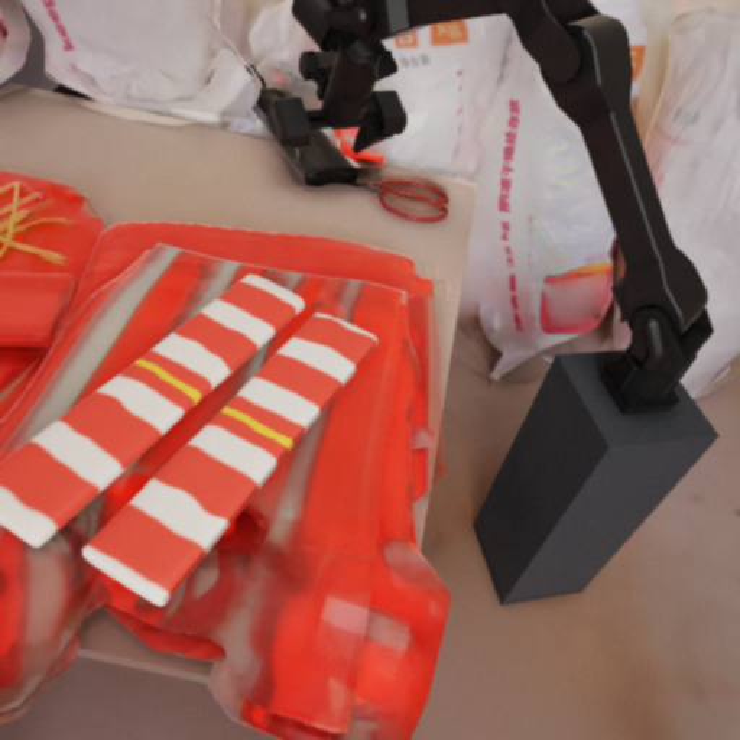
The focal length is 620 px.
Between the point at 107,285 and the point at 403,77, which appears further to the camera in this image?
the point at 403,77

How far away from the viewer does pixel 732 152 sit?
3.381ft

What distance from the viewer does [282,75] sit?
117.9 cm

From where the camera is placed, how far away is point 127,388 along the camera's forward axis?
53.3cm

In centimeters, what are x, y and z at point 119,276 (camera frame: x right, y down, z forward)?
(-27.2, -10.1, 66.8)

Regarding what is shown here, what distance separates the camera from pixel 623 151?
57.9cm

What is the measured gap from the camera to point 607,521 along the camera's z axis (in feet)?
2.62

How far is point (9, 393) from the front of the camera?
59.6cm

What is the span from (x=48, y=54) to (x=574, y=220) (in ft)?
3.07

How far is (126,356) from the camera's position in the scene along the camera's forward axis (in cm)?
58.4

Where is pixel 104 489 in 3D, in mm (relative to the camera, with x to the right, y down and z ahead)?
(-210, 94, 487)

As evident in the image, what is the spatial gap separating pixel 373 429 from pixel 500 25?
75.1cm

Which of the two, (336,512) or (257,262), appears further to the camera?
(257,262)

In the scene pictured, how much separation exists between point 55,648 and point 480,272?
92.6 cm

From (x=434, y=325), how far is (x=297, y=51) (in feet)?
2.07

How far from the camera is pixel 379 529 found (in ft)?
1.67

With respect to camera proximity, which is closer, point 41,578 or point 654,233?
point 41,578
